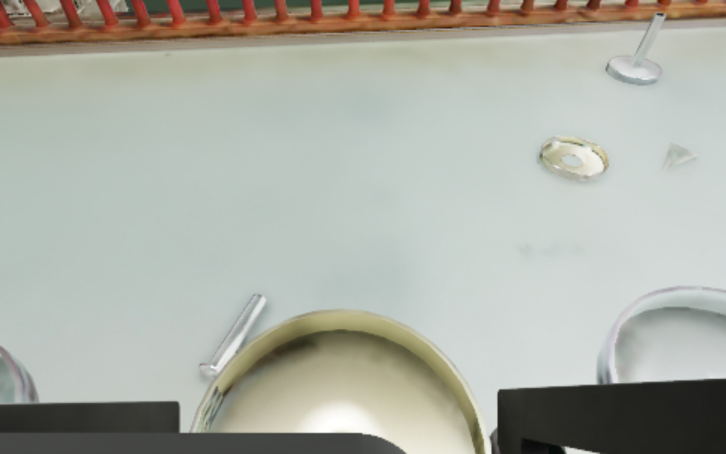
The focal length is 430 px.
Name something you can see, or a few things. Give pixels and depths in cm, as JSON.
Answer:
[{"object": "small round cap", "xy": [598, 167], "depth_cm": 45.3}, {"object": "short silver tube", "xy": [260, 301], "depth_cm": 32.9}, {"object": "red peg rack", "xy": [248, 24], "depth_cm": 62.8}]

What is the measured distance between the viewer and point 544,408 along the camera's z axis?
8.5 centimetres

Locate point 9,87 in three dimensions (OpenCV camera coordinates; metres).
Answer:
(-0.473, -0.186, 0.560)

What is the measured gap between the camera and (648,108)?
0.530m

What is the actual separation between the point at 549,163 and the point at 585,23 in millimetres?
362

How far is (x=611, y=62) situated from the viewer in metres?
0.589

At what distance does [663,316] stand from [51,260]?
1.400 feet

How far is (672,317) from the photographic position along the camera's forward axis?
5.01 inches

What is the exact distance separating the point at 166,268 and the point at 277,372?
0.288 meters

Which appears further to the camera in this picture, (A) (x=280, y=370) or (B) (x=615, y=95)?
(B) (x=615, y=95)

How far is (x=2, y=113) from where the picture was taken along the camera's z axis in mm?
519

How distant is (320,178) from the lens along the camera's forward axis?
44.1cm

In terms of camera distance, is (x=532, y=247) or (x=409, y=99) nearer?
(x=532, y=247)

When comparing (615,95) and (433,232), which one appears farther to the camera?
(615,95)

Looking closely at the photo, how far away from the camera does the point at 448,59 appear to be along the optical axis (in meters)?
0.615

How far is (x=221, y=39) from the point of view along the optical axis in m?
0.632

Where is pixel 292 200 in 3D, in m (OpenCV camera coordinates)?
(-0.069, -0.026, 0.418)

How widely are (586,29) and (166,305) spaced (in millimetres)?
704
